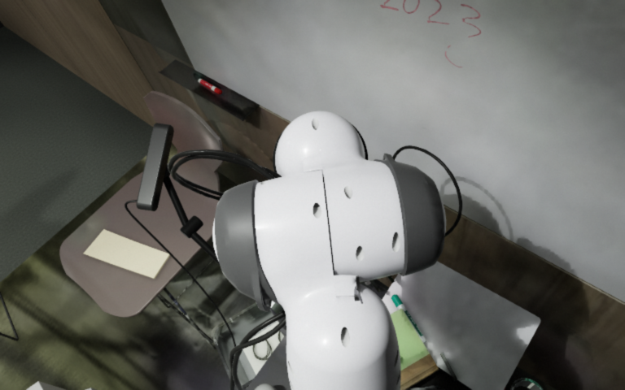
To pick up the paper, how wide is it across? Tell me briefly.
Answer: The width across the paper works out to 0.09 metres.
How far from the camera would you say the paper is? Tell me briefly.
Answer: Along the camera's viewing axis, the paper is 1.38 metres out.
